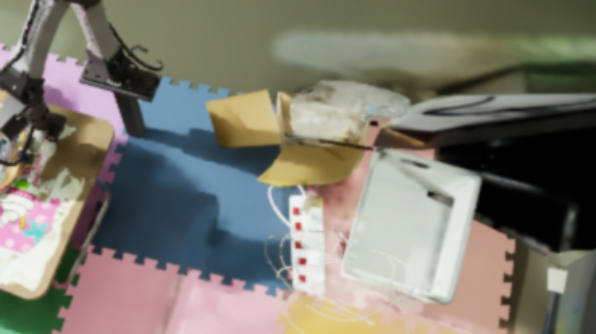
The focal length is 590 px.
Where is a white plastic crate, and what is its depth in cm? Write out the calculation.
Pixel: (430, 249)
Endpoints: (357, 211), (466, 241)
Span in pixels = sqrt((466 - 357)^2 + (241 - 211)^2) = 113 px
Physical span: about 29.8 cm
Distance = focal length * physical span / span in pixels = 590 * 29.8 / 113 = 155.6 cm
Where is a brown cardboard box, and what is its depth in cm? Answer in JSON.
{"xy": [247, 116], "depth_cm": 171.6}
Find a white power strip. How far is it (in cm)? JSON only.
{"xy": [312, 218], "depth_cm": 171.6}
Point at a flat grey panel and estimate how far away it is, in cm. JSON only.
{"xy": [449, 123], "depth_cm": 172.5}
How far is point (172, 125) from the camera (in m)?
1.89
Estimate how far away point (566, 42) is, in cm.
196.8
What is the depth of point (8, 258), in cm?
144.0
